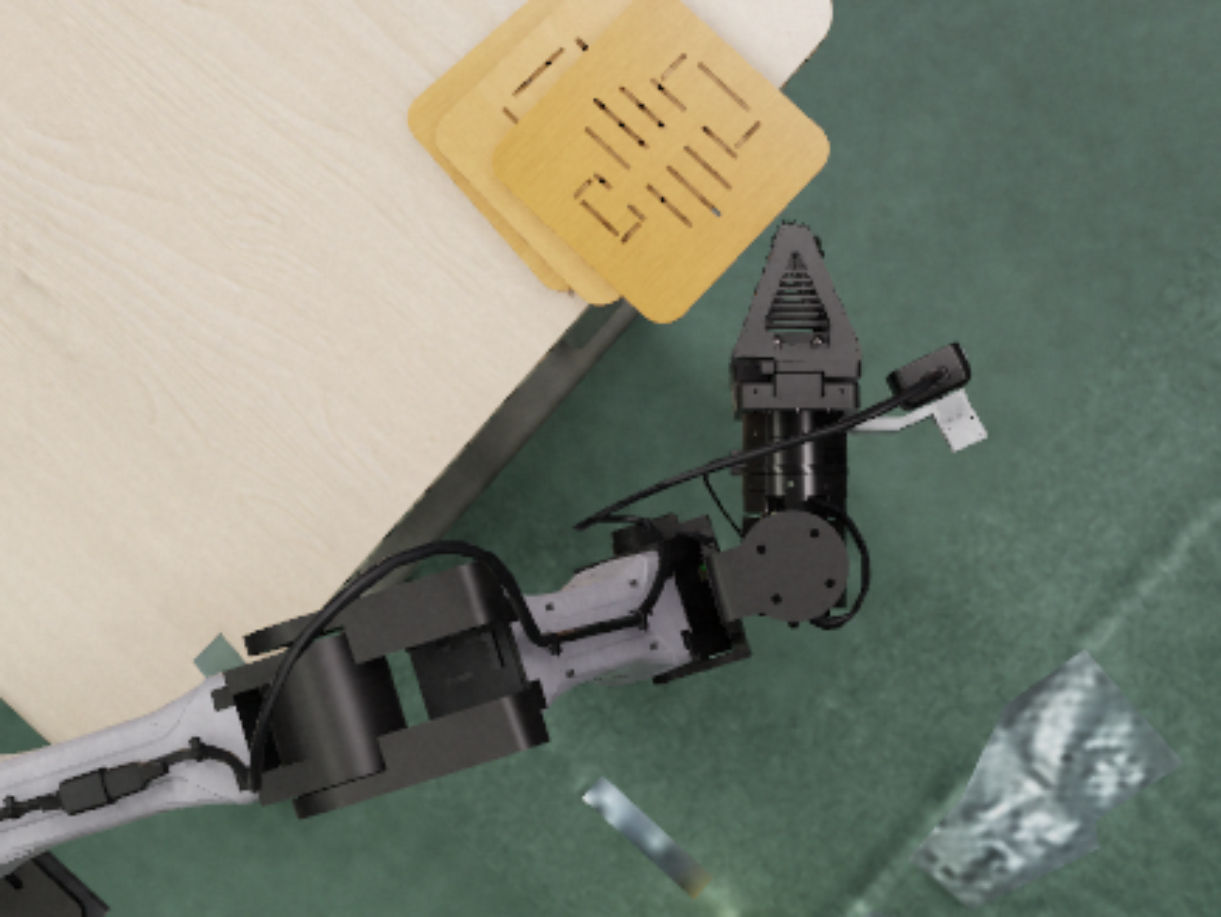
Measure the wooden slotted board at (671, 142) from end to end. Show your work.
Actual span ≈ 14.2 cm
Edge pixels: (571, 249), (748, 62)
Span in the image = √((748 - 571)² + (249 - 62)²) = 257 px
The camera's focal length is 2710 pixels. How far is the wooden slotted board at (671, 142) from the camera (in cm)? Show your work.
Distance = focal length · actual span / span in the image = 2710 · 14.2 / 257 = 149.7 cm
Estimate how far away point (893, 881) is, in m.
2.106
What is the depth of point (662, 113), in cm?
149.1
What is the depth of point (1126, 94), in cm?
215.7
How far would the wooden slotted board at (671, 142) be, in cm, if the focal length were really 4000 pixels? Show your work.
Distance = focal length · actual span / span in the image = 4000 · 14.2 / 257 = 221.0 cm
